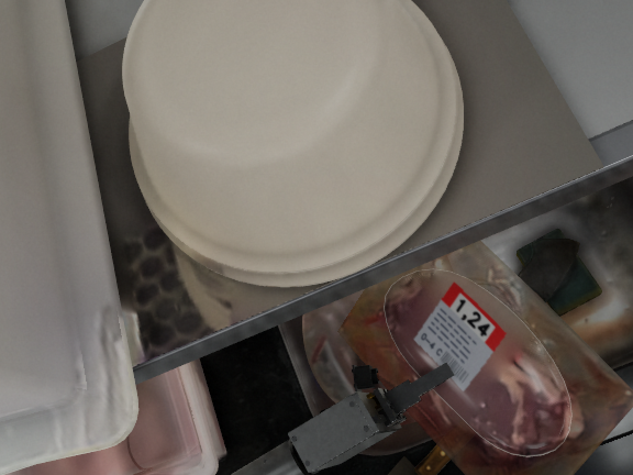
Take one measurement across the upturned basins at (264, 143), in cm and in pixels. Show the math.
Physical size ≈ 17.1 cm
Endpoints: (129, 143), (461, 143)
Size in pixels = 461 - 129 = 332 px
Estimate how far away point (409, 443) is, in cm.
111.8
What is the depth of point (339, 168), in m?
0.329
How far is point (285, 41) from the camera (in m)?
0.326
